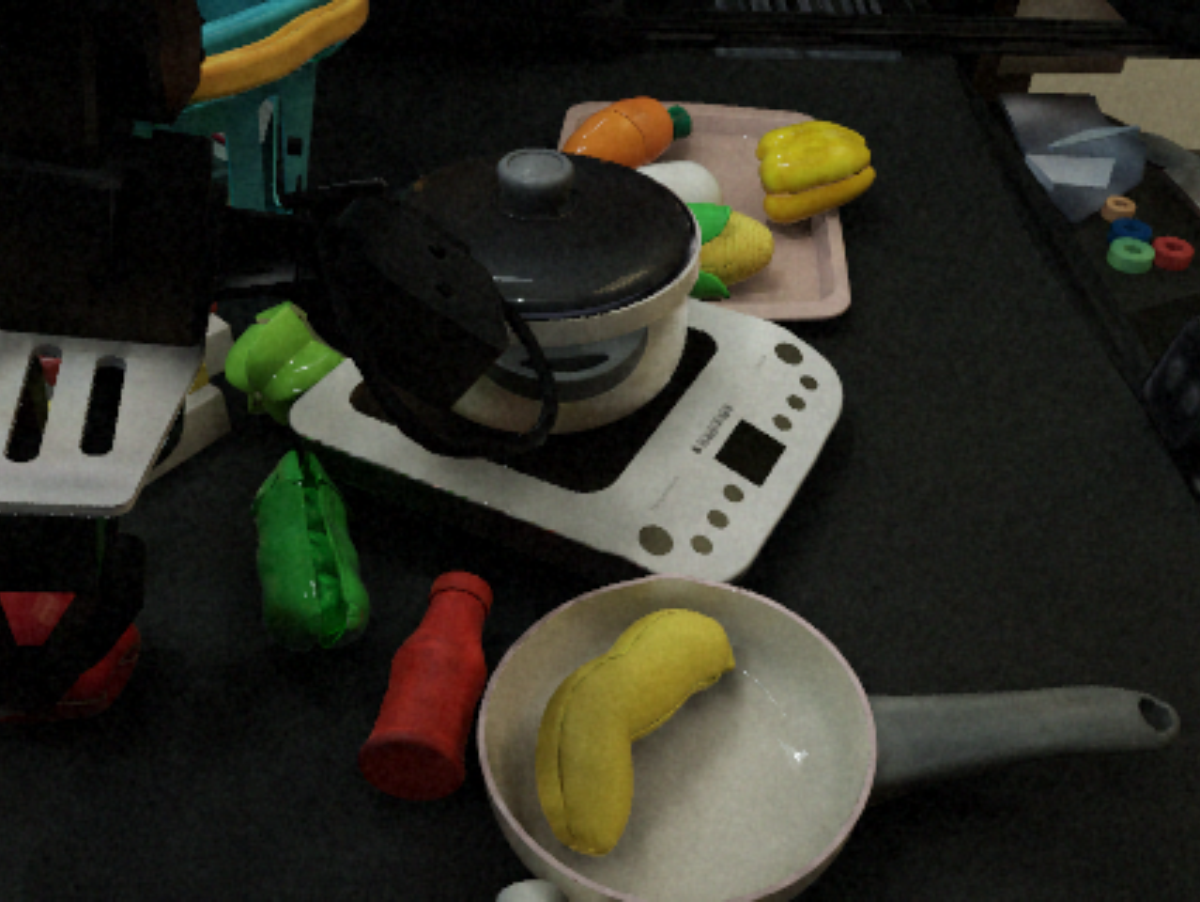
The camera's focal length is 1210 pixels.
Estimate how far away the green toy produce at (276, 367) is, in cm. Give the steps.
Real span ≈ 3.6 cm
Opposite edges: (247, 400), (308, 332)
Span in pixels = √((308 − 247)² + (400 − 332)²) = 91 px
Distance = focal length × real span ÷ span in pixels = 1210 × 3.6 ÷ 91 = 47.9 cm
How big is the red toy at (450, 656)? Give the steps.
Real span ≈ 7.7 cm
Opposite edges: (400, 797), (479, 578)
Span in pixels = √((479 − 400)² + (797 − 578)²) = 233 px
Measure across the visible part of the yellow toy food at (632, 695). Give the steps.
Real span ≈ 7.8 cm
Opposite edges: (549, 821), (688, 612)
Span in pixels = √((688 − 549)² + (821 − 612)²) = 251 px
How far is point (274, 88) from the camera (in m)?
0.53
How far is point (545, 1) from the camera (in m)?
0.77
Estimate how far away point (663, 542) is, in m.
0.41
